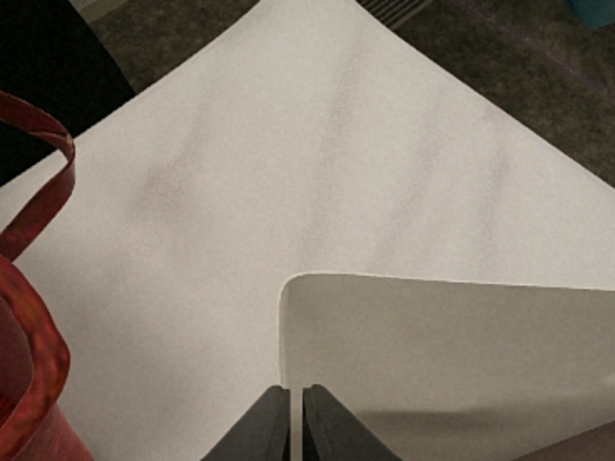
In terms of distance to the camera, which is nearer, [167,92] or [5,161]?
[167,92]

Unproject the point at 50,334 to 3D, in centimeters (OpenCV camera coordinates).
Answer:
(-10.1, 4.1, 29.1)

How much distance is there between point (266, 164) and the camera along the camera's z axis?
21.37 inches

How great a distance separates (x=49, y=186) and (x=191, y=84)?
0.258m

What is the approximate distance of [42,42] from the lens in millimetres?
945

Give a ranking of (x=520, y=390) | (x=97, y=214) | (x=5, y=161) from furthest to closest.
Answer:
(x=5, y=161)
(x=97, y=214)
(x=520, y=390)

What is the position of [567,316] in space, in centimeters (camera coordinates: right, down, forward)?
(4.0, 1.3, 11.7)

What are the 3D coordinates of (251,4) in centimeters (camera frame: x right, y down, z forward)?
(-12.2, -49.4, 160.2)

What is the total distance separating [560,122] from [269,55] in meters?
1.096

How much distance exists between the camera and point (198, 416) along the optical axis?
1.478ft

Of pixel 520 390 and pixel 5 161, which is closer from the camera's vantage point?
pixel 520 390

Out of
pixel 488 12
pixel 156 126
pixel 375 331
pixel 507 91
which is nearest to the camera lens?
pixel 375 331

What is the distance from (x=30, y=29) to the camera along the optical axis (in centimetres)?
95.3

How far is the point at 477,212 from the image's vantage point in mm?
543

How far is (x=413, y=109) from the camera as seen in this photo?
1.911 feet

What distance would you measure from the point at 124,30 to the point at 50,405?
1365mm

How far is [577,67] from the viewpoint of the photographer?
1615 millimetres

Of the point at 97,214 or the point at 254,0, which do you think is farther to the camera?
the point at 254,0

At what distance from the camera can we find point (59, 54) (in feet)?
3.083

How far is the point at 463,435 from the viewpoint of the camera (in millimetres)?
191

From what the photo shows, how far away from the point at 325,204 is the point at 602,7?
133.9 cm

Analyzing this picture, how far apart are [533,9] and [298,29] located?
1.245 m

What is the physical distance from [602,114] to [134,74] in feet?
3.184
